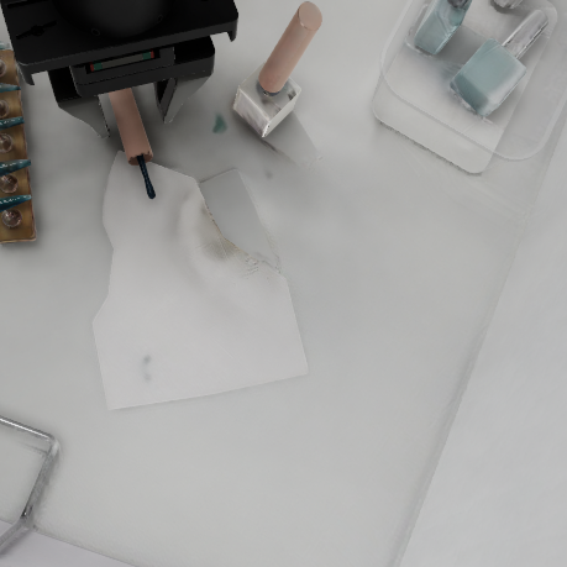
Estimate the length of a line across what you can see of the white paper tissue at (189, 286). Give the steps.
Actual size ≈ 14.2 cm
Edges: (167, 168), (209, 395)
Apparent size = sqrt((209 - 167)^2 + (395 - 168)^2) = 231 px
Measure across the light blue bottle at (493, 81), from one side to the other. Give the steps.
Actual size ≈ 3.3 cm
Edges: (469, 60), (508, 95)
Apparent size = sqrt((508 - 469)^2 + (95 - 60)^2) = 52 px
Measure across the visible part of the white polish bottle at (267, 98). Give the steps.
Actual size ≈ 3.3 cm
Edges: (247, 78), (285, 116)
Apparent size = sqrt((285 - 247)^2 + (116 - 78)^2) = 54 px
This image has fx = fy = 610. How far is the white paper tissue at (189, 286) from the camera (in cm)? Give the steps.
Distance = focal length * actual size / apparent size = 610 * 14.2 / 231 = 37.5 cm
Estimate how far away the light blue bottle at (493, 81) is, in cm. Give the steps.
Distance = focal length * actual size / apparent size = 610 * 3.3 / 52 = 38.7 cm
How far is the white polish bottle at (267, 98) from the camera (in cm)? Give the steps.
Distance = focal length * actual size / apparent size = 610 * 3.3 / 54 = 37.3 cm
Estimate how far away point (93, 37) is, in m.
0.27
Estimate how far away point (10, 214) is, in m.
0.35
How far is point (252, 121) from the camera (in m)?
0.38
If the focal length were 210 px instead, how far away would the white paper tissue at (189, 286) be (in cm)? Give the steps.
Distance = focal length * actual size / apparent size = 210 * 14.2 / 231 = 12.9 cm
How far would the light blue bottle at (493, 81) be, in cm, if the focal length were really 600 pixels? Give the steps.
Distance = focal length * actual size / apparent size = 600 * 3.3 / 52 = 38.1 cm
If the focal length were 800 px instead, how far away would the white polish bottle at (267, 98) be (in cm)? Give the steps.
Distance = focal length * actual size / apparent size = 800 * 3.3 / 54 = 48.9 cm
